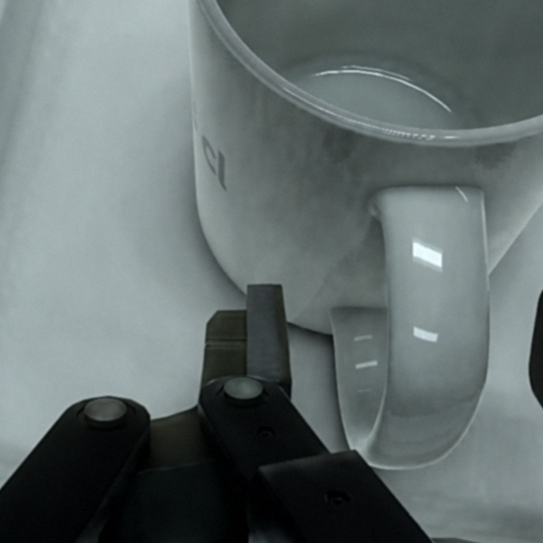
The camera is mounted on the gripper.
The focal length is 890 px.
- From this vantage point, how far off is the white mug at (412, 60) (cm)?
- 24.1 centimeters
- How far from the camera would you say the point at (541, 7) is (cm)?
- 19.4 centimeters
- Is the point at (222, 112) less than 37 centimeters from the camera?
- yes
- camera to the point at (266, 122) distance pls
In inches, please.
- 5.8 inches
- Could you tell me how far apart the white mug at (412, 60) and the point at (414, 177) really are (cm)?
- 10.6 centimeters
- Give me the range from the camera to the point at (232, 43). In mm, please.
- 139 millimeters
